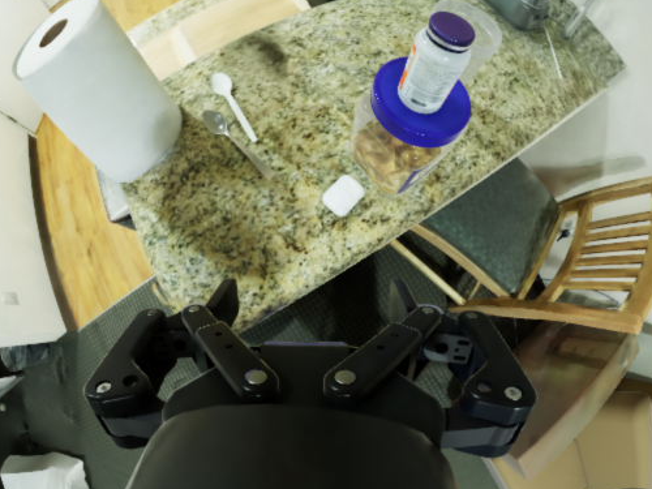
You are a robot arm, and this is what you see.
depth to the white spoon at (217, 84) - 47 centimeters.
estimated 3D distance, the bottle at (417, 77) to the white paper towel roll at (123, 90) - 35 centimeters.
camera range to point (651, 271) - 39 centimeters.
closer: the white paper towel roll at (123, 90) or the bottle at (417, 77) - The bottle.
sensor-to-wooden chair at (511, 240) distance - 77 centimeters.
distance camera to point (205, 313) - 12 centimeters.
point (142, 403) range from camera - 7 centimeters.
